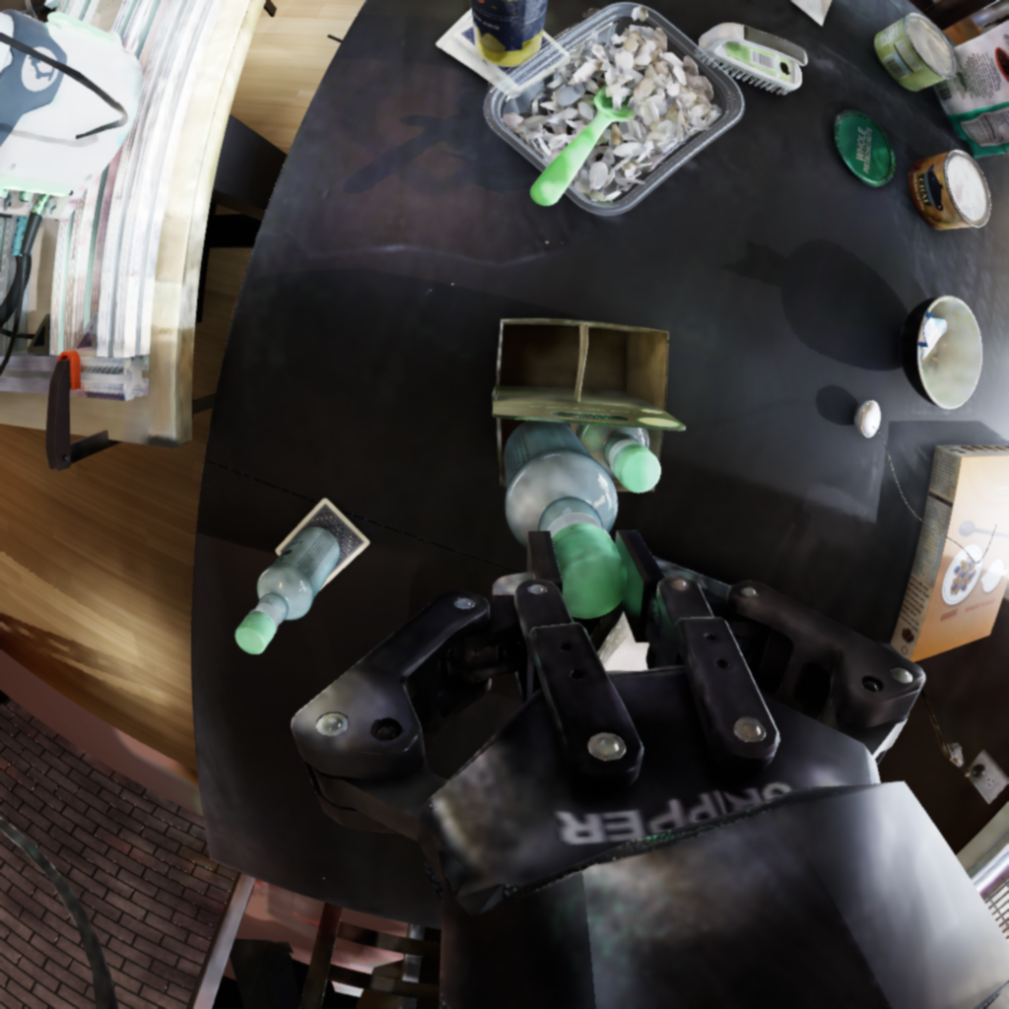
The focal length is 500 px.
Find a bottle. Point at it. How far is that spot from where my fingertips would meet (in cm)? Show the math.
Where the fingertips would meet: pixel (581, 556), depth ≈ 17.1 cm
Bottle: pixel (558, 485), depth ≈ 20.0 cm
Ahead = object depth − fingertip depth = 20.0 − 17.1 = 2.9 cm
Right of the fingertips ≈ -0.5 cm
Down from the fingertips ≈ -2.6 cm
Total distance = √(ahead² + right² + down²) = √(2.9² + (-0.5)² + (-2.6)²) = 3.9 cm
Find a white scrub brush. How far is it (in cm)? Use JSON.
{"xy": [752, 43], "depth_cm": 25.2}
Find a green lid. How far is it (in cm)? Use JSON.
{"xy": [857, 151], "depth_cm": 32.2}
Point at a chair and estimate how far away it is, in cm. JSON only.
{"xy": [407, 945], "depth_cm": 92.2}
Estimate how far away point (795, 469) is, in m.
0.45
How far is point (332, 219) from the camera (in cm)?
36.6
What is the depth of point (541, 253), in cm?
38.1
